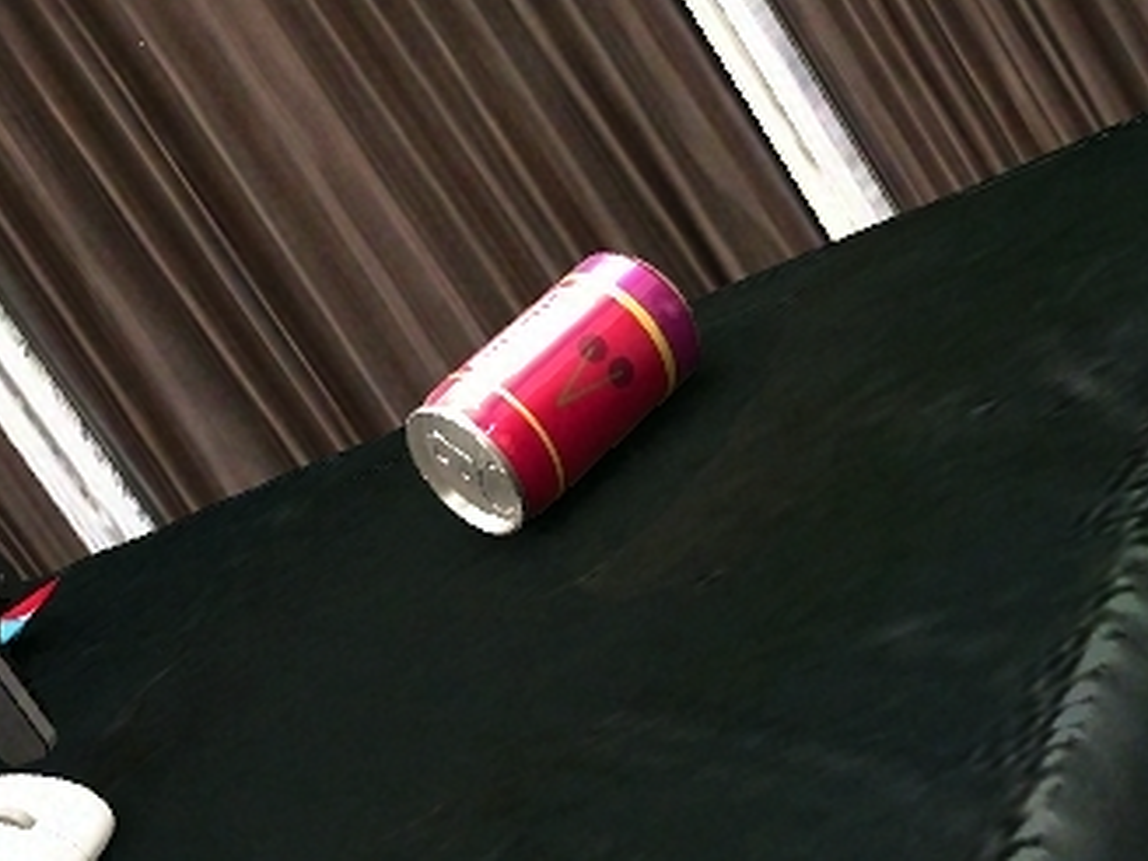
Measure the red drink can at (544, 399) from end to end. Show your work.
Physical size ~ 10.0 cm
Edge pixels: (437, 495), (672, 287)
Size in the image = sqrt((672 - 437)**2 + (495 - 287)**2) = 314 px
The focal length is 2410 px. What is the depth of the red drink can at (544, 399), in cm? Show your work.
Depth = focal length * physical size / size in the image = 2410 * 10.0 / 314 = 76.8 cm
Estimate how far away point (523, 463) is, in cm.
73.3
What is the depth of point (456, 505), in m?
0.77
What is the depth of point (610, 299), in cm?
76.0
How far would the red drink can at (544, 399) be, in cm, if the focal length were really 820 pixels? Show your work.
Depth = focal length * physical size / size in the image = 820 * 10.0 / 314 = 26.1 cm
